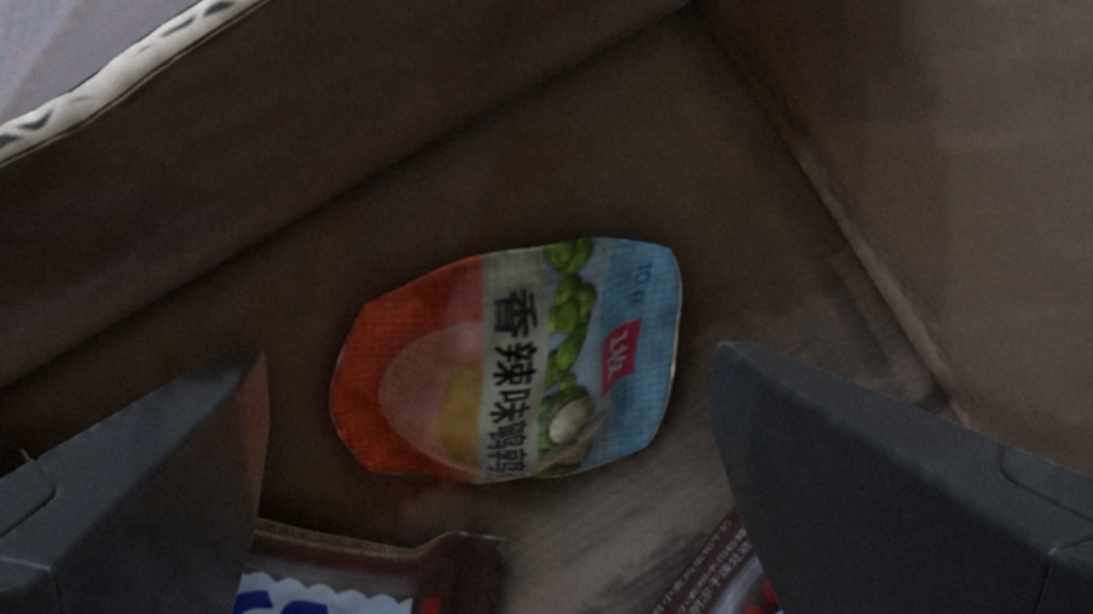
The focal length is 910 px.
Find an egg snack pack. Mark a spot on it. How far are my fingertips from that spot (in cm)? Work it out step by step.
Where the fingertips would meet: at (489, 388), depth ≈ 11.0 cm
Egg snack pack: at (474, 347), depth ≈ 11.8 cm
Forward = object depth - fingertip depth = 11.8 - 11.0 = 0.8 cm
Right of the fingertips ≈ -0.1 cm
Down from the fingertips ≈ -0.4 cm
Straight-line distance = sqrt(forward^2 + right^2 + down^2) = sqrt(0.8^2 + (-0.1)^2 + (-0.4)^2) = 0.9 cm
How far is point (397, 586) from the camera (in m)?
0.121
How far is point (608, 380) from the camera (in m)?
0.128
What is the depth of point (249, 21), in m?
0.078
